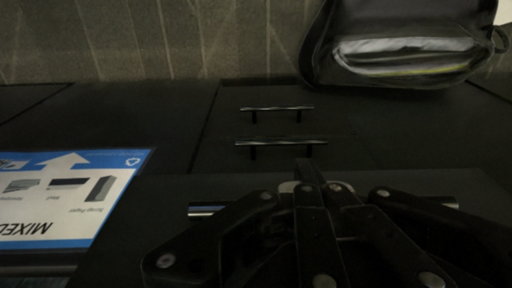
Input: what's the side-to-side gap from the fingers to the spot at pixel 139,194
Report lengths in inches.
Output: 4.8 inches left.
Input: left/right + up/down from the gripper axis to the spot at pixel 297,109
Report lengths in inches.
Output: 2.4 inches right / 1.7 inches down.
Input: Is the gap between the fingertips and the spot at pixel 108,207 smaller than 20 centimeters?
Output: No.
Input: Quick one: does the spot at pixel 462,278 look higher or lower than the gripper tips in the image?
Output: Lower.
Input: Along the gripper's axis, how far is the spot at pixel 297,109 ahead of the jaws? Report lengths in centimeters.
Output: 41.9 centimeters.
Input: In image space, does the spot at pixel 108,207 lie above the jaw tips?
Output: No.
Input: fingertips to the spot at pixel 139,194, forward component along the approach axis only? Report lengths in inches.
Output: 1.9 inches.
